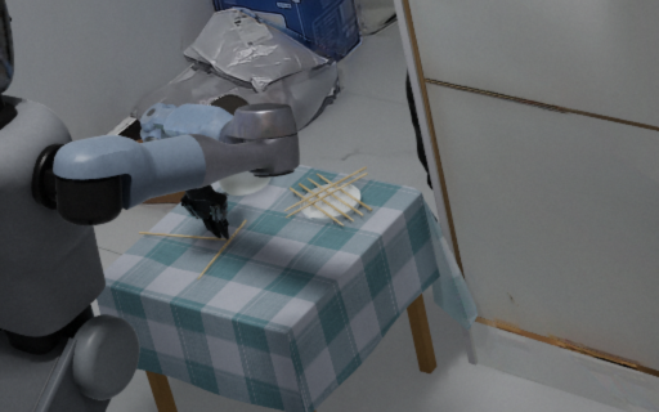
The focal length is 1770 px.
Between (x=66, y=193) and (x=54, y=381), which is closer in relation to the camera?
(x=66, y=193)

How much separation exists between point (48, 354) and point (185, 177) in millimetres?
419

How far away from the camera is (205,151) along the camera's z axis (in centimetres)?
281.2

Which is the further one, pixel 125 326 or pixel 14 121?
pixel 125 326

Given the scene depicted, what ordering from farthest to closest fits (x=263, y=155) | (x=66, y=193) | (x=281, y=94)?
1. (x=281, y=94)
2. (x=263, y=155)
3. (x=66, y=193)

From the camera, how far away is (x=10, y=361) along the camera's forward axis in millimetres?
2994

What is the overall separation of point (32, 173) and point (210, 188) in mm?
652

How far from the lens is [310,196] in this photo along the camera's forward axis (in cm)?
351.6

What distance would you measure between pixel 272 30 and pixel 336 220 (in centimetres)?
140.6

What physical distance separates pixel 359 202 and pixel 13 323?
0.825 metres

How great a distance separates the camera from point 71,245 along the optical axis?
286.9 centimetres

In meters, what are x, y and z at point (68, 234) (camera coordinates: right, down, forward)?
(-0.420, 0.047, 2.846)

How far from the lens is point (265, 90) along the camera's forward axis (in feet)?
15.200

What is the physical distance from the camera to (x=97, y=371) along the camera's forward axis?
294.0cm

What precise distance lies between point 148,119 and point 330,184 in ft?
1.638

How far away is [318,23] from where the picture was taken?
4.772m

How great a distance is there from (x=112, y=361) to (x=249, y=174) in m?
0.720

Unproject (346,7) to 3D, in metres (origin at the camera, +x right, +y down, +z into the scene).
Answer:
(0.048, -0.544, 4.839)

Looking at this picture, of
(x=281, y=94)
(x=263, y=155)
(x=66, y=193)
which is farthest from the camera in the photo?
(x=281, y=94)

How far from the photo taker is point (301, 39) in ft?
15.653

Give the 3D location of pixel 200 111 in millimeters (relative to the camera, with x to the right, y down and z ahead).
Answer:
(-225, -165, 3080)

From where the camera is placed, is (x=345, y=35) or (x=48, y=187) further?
(x=345, y=35)

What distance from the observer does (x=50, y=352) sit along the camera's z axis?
296.4cm
